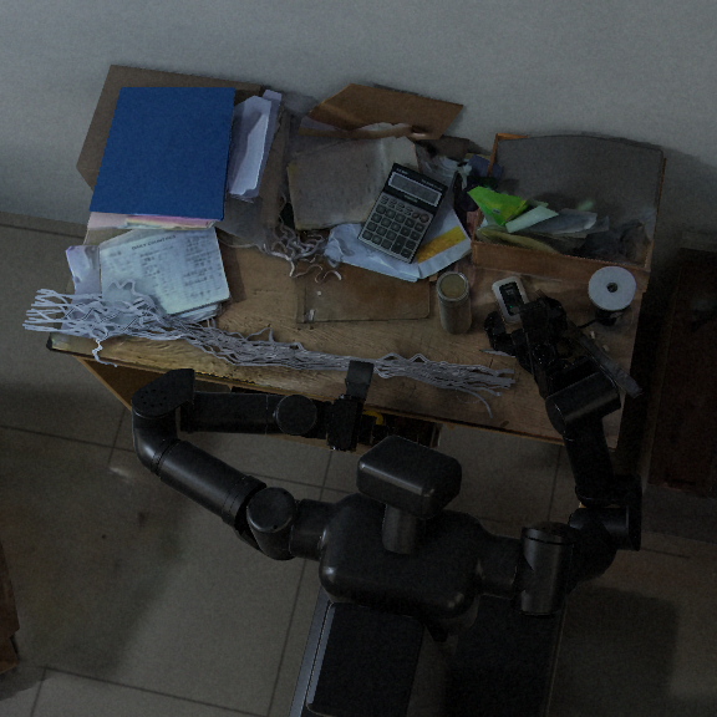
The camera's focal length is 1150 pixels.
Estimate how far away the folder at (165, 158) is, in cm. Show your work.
Physical size ≈ 34.0 cm
Opposite edges: (102, 158), (267, 158)
Size in pixels = 267 − 102 = 165 px
Distance = focal length × physical size ÷ size in pixels = 1150 × 34.0 ÷ 165 = 237.0 cm
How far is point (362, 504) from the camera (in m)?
1.875
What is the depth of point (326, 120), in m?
2.459
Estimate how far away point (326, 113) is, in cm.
243.9
